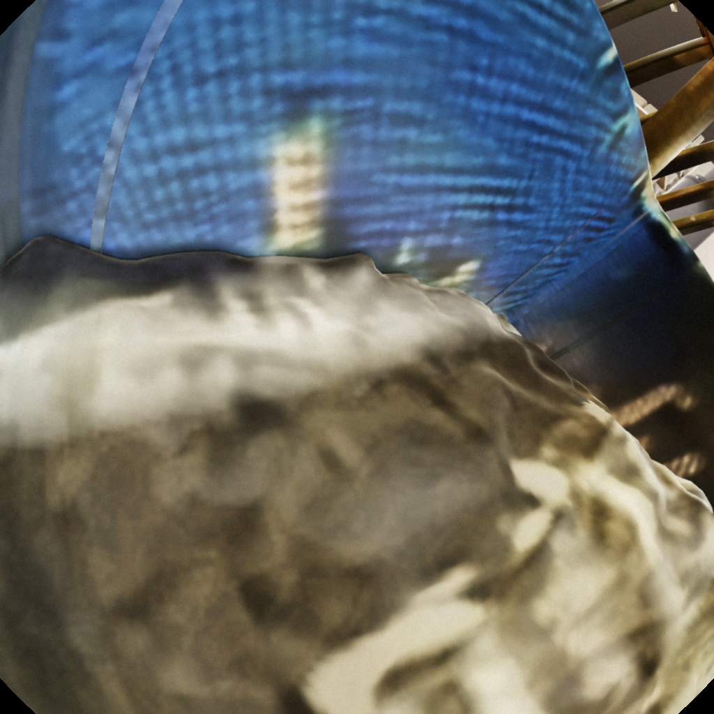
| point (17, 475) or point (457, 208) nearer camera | point (17, 475) |
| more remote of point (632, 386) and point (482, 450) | point (632, 386) |
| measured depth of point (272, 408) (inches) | 3.5 |
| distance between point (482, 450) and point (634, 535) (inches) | 2.5 |
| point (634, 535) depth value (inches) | 2.7 |
